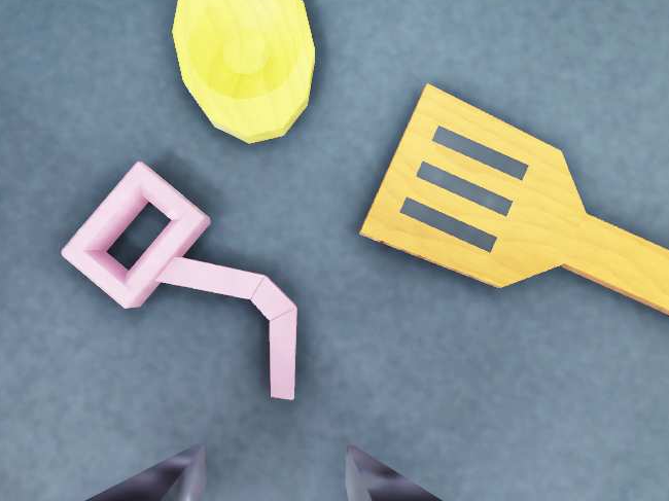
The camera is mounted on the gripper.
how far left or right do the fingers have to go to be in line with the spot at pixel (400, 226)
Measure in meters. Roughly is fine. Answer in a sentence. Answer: The side offset from the fingertips to the spot at pixel (400, 226) works out to 0.03m to the right.
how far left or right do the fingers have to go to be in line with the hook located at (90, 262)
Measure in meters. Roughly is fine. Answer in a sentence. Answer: The side offset from the fingertips to the hook located at (90, 262) works out to 0.05m to the left.
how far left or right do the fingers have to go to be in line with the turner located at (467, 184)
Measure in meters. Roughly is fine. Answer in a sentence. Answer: The side offset from the fingertips to the turner located at (467, 184) works out to 0.05m to the right.
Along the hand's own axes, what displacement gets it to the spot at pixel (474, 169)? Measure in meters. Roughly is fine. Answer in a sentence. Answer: The hand-frame displacement from the fingertips to the spot at pixel (474, 169) is 0.05m to the right, 0.04m up and 0.06m forward.
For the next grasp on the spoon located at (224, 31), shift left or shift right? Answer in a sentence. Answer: From the hand's current position, the spoon located at (224, 31) is to the left.
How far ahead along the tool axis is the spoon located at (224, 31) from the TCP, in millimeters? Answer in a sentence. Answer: Along the tool axis, the spoon located at (224, 31) sits beyond the tool tip by 75mm.
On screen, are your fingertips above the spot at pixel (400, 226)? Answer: No.
